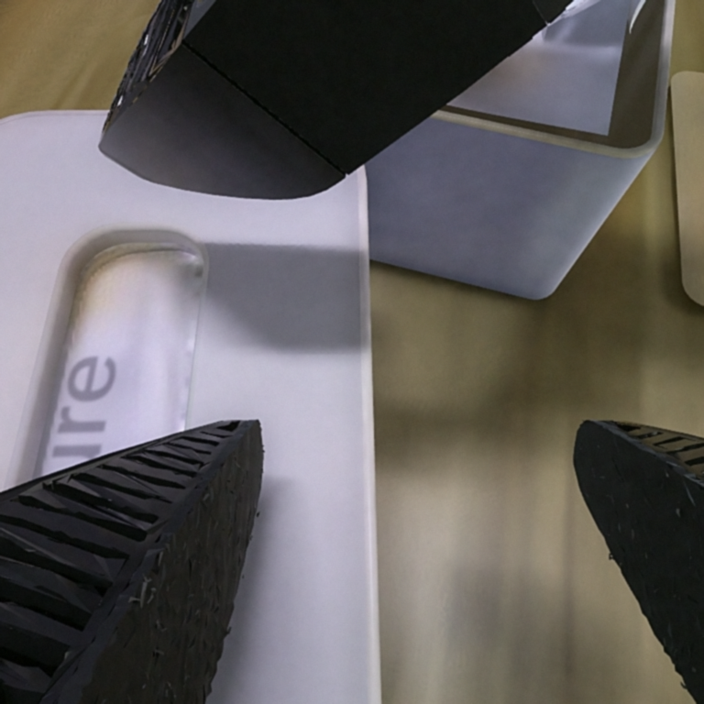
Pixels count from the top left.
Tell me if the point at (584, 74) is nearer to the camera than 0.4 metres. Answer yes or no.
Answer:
Yes.
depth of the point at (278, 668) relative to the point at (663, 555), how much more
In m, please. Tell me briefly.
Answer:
The gap is 0.03 metres.
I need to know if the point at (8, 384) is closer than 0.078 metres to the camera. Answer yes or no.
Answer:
No.
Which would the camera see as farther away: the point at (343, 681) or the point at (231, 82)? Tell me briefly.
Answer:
the point at (343, 681)
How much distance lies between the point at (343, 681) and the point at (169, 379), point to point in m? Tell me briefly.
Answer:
Approximately 0.07 metres.
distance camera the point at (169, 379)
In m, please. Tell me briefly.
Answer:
I'd say 0.13 metres.
